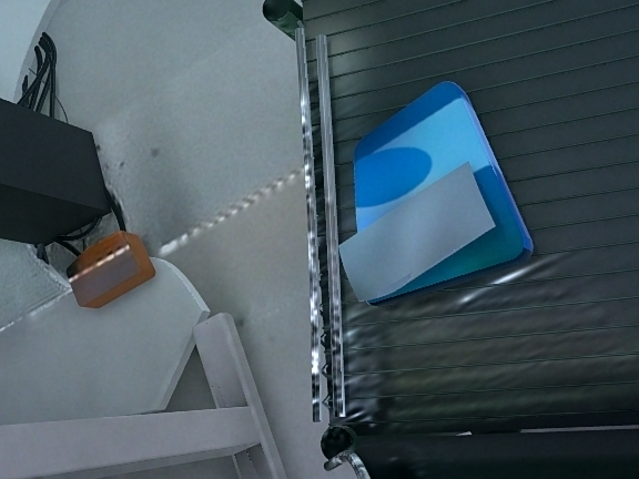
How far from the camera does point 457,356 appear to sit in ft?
1.842

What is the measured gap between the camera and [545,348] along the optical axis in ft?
1.764

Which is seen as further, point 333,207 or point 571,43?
point 333,207

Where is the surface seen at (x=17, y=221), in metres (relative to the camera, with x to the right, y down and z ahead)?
(-0.439, -0.027, 1.207)

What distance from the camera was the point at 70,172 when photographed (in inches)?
48.33

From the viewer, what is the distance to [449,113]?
0.559m

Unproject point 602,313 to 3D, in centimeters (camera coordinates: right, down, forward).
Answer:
(17.7, 4.6, 52.6)

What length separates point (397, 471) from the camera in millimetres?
510

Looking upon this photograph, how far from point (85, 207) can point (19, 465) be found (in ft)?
1.911

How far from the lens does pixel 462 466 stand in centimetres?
49.8

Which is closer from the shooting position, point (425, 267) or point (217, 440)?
point (425, 267)

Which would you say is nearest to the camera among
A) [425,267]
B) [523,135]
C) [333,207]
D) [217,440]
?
[425,267]

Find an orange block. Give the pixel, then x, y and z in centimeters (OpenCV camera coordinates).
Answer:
(94, 265), at (-32.5, 3.8, 120.6)

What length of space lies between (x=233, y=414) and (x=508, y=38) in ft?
2.110

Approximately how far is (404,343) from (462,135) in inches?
5.77

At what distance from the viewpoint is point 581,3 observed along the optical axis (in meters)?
0.558

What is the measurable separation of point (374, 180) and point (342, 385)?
0.144 meters

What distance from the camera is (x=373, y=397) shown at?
1.904ft
